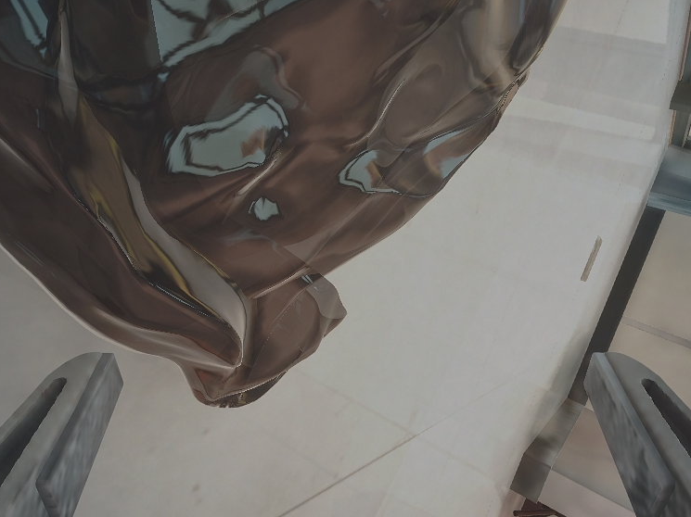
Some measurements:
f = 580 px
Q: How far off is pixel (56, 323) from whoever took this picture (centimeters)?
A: 18.5 centimeters
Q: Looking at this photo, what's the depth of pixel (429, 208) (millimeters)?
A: 421 millimeters
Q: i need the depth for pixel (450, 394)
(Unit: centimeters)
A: 69.0 centimeters
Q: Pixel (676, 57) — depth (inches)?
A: 62.2 inches
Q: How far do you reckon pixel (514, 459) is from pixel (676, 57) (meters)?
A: 1.210 meters
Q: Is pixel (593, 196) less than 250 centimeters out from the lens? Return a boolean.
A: true
